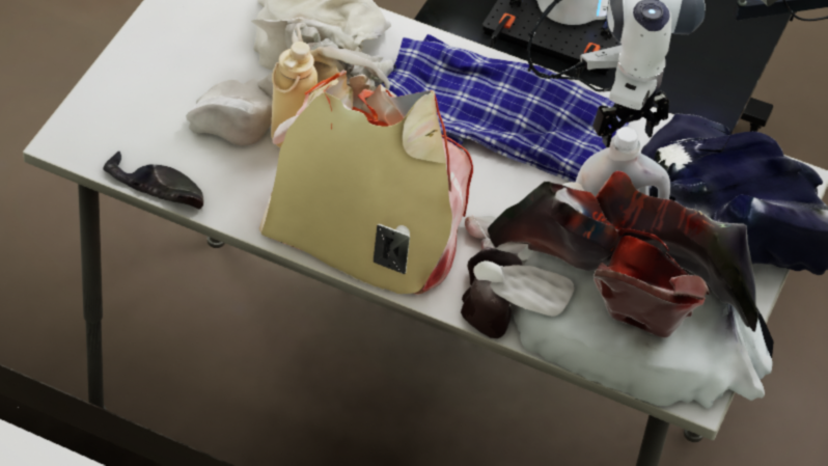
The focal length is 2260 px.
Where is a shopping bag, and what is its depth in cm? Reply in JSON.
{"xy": [379, 175], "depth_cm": 438.9}
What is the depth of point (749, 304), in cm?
429.8
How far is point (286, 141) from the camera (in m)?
4.44
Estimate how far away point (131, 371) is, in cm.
552.1
